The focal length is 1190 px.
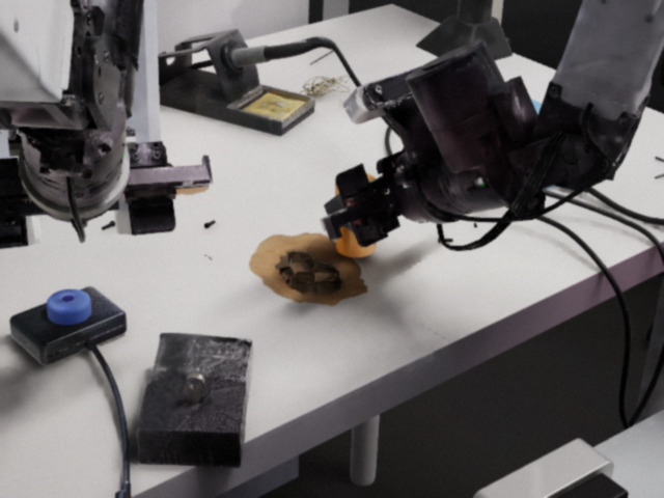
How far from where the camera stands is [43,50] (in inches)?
20.84

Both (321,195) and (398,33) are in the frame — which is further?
(398,33)

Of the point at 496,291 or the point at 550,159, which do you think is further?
the point at 496,291

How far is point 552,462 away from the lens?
58.5 centimetres

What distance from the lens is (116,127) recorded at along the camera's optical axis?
2.102ft

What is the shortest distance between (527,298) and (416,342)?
0.373 feet

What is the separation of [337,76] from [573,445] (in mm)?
800

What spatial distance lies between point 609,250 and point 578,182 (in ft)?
0.785

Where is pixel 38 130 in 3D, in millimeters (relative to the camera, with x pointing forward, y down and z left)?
(632, -63, 156)

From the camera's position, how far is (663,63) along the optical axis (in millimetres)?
2135

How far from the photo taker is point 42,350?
0.842 metres

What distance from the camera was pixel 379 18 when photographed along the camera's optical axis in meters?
1.500

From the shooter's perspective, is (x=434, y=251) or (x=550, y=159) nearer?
(x=550, y=159)

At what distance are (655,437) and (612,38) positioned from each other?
0.261m

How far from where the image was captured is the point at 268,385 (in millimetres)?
842

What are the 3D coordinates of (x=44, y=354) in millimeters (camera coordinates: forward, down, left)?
(843, 75, 204)

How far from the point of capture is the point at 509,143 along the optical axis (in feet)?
2.723
